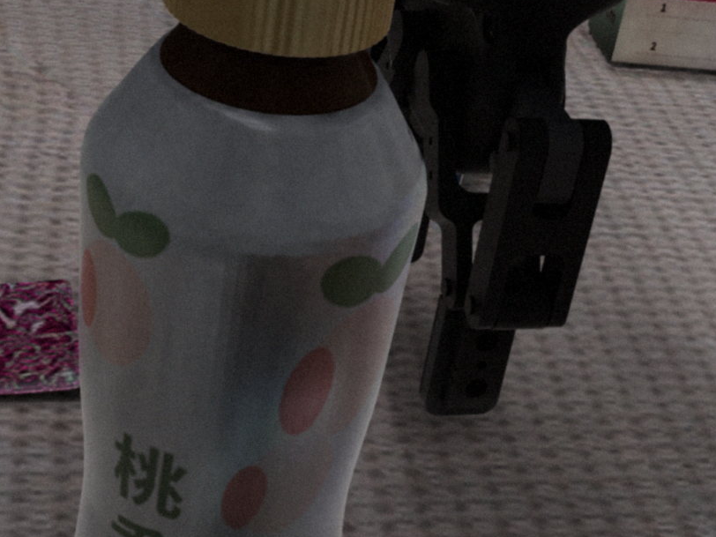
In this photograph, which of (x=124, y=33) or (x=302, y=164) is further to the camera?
(x=124, y=33)

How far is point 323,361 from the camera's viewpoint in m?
0.259

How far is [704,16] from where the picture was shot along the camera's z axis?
71.9 cm

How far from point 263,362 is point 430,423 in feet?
0.713

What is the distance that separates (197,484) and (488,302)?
0.126 meters

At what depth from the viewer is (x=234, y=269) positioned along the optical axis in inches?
9.58

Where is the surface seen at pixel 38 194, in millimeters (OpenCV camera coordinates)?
(-115, -27, 547)

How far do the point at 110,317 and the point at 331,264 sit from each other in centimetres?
4.2

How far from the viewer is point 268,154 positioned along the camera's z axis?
0.241m

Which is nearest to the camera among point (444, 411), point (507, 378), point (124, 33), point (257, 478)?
point (257, 478)

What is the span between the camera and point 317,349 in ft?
0.843

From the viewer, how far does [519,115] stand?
37.3cm

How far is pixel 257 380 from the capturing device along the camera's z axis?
257mm

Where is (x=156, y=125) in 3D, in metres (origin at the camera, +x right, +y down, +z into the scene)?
(-0.033, -0.023, 0.245)

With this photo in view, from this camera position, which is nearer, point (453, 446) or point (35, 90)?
point (453, 446)

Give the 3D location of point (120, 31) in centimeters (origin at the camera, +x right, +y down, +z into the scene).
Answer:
(-10.5, -10.5, 67.4)

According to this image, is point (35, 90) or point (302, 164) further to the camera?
point (35, 90)

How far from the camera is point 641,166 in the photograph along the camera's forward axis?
25.18 inches

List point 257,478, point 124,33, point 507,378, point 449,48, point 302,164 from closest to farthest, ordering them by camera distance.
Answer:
point 302,164
point 257,478
point 449,48
point 507,378
point 124,33

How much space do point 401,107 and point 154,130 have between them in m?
0.210

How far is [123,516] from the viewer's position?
28.4 cm

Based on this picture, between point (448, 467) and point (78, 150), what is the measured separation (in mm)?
213
